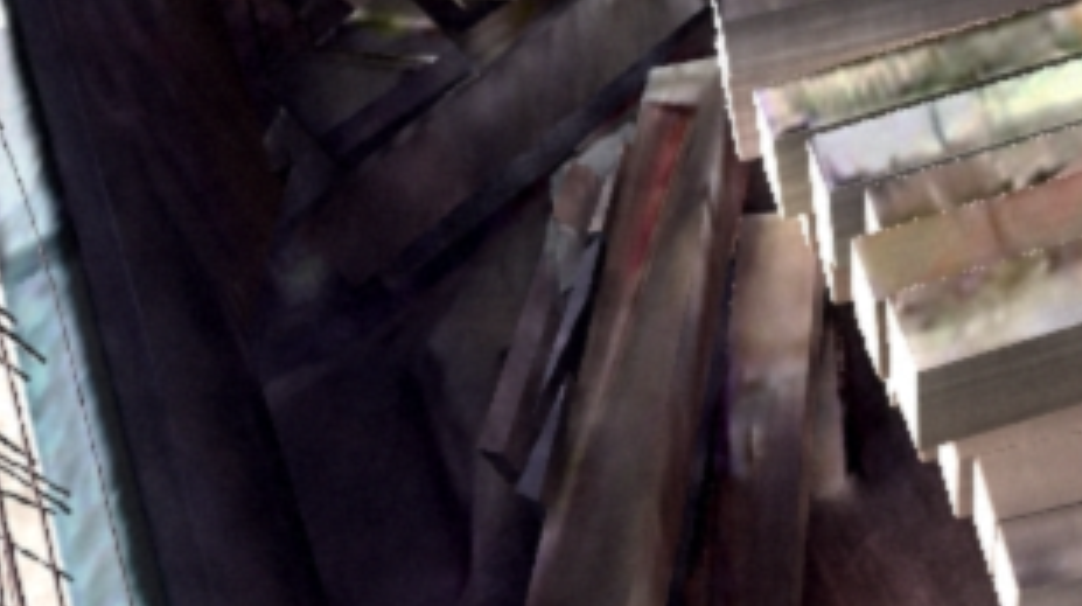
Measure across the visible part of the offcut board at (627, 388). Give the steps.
True size ≈ 6.0 cm
Opposite edges: (578, 379), (703, 402)
Apparent size = √((703 - 578)² + (402 - 379)²) = 127 px
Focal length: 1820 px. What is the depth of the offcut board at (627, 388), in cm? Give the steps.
Depth = focal length × true size / apparent size = 1820 × 6.0 / 127 = 86.0 cm
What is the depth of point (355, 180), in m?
0.910
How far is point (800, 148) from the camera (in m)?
0.688
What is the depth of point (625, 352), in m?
0.841
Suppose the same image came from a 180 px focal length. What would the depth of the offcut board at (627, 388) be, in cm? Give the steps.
Depth = focal length × true size / apparent size = 180 × 6.0 / 127 = 8.5 cm
